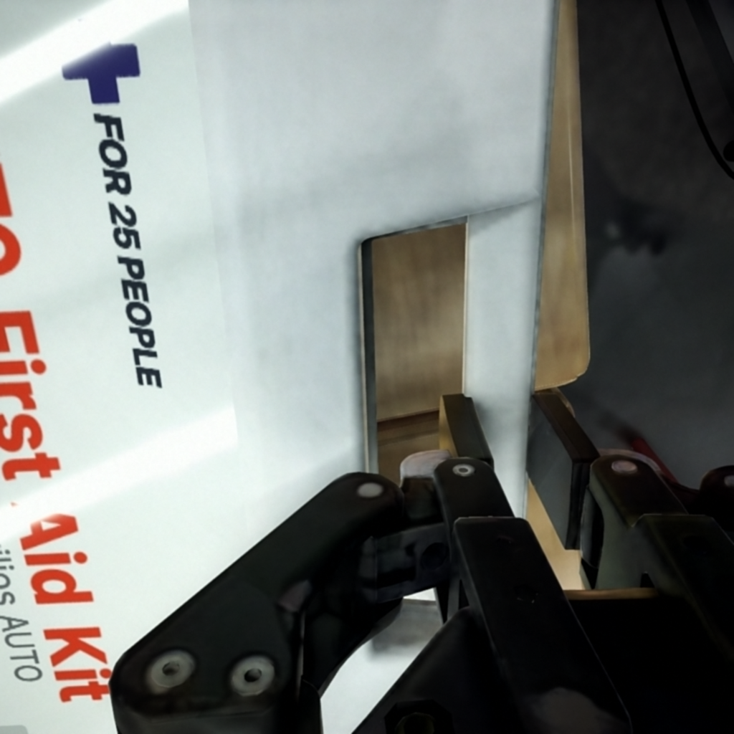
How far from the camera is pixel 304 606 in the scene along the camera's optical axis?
0.090m

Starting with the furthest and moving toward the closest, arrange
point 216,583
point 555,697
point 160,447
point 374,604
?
point 160,447, point 374,604, point 216,583, point 555,697

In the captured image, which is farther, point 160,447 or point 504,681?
point 160,447

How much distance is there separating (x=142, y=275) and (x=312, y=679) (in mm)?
79

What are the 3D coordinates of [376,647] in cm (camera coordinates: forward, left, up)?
(17.0, -0.3, -7.4)

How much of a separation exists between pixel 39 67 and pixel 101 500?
3.43 inches

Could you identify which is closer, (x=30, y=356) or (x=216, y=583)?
(x=216, y=583)

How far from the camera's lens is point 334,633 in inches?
4.47

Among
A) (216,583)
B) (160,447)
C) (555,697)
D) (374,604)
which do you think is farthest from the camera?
(160,447)

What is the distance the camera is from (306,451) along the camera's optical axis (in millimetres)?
141

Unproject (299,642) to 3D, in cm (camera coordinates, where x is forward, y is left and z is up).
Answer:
(8.3, 0.9, -3.6)

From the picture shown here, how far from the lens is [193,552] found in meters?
0.147

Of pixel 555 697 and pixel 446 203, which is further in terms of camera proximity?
pixel 446 203

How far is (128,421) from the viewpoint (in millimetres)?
136

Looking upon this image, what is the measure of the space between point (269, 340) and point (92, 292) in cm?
3.5

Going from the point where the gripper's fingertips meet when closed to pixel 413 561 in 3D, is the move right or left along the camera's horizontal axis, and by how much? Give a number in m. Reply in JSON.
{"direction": "left", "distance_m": 0.025}

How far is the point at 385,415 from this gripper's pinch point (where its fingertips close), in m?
0.097

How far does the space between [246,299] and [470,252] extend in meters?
0.052

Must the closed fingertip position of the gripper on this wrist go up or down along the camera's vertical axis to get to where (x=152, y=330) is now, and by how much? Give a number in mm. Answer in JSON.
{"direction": "up", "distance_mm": 23}

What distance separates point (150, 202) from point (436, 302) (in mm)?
143

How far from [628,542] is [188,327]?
89 mm

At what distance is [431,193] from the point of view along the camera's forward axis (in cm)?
13.1

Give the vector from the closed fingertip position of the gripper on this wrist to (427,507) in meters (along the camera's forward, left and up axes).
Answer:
(-0.047, 0.022, -0.010)

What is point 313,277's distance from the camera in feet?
0.423

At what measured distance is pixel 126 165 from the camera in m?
0.118

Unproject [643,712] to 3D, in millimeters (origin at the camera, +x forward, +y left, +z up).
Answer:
(74, -32, -40)

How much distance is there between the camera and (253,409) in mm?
136
